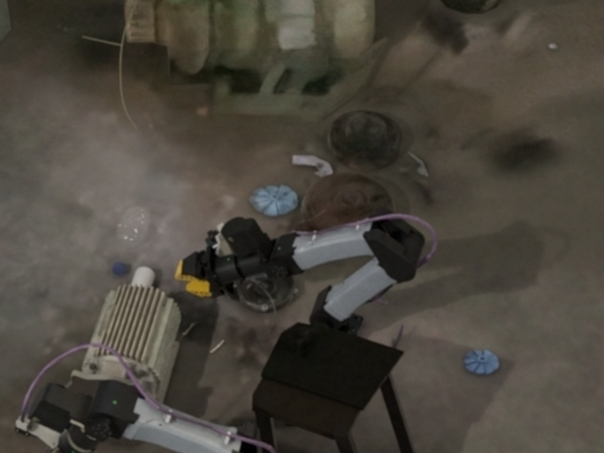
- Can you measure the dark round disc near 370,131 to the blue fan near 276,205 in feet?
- 1.0 ft
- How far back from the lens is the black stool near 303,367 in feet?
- 8.1 ft
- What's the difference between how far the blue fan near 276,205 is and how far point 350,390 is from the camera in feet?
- 2.5 ft
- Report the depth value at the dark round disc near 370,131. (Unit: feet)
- 10.9 ft
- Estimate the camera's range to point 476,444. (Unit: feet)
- 9.0 ft
